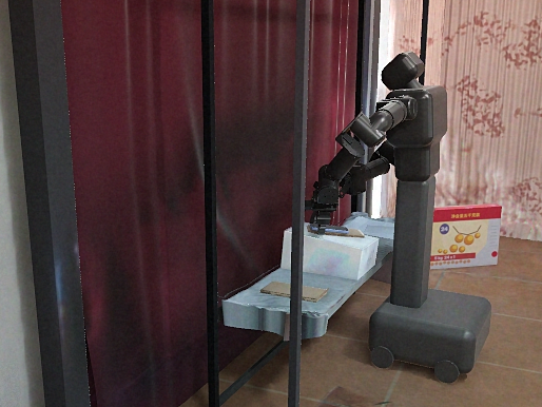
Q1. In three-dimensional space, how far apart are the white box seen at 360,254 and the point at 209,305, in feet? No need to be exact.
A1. 2

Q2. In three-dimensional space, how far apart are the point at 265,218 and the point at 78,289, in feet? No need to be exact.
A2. 4

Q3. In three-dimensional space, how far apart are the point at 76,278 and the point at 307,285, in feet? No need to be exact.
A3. 3

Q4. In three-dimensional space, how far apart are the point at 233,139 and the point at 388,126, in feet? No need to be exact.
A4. 2

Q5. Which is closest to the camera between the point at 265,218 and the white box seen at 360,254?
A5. white box seen at 360,254

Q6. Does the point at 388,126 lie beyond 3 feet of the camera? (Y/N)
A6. Y.

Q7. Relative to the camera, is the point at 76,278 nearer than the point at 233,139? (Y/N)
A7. Y.

